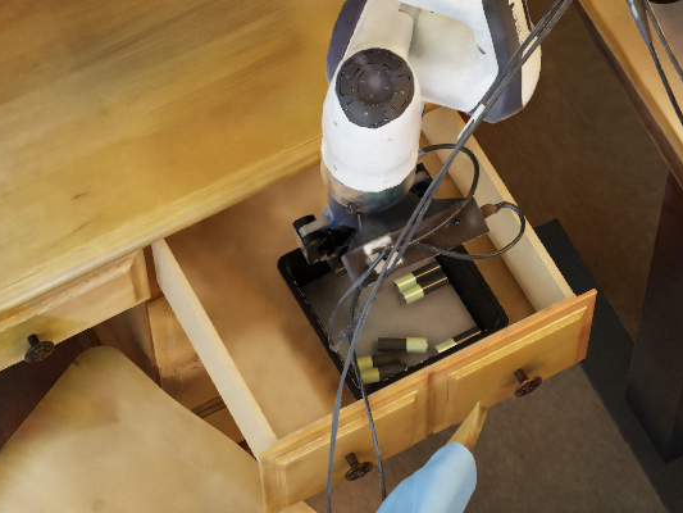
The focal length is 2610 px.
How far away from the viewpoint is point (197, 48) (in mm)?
2543

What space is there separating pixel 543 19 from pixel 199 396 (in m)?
1.00

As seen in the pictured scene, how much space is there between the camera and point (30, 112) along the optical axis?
8.244 ft

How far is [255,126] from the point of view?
2.50 metres

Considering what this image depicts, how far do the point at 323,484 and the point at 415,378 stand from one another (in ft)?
0.51

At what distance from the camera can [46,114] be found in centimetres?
251.1

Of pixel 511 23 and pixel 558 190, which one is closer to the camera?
pixel 511 23

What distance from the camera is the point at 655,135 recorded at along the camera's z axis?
2.50m

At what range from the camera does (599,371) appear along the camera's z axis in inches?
121.57

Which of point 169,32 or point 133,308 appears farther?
point 133,308

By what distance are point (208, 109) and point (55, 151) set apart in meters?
0.15

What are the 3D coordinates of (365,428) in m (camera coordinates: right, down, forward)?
(0.023, 0.161, 2.438)

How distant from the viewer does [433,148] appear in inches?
95.26

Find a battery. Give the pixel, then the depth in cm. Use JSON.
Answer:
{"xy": [431, 282], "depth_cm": 259.4}

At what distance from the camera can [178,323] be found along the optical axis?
267.9 cm

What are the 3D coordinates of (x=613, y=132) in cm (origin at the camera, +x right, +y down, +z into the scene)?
(35.1, -16.0, 336.0)

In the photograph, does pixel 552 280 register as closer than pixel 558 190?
Yes

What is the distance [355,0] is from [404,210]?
0.20 metres
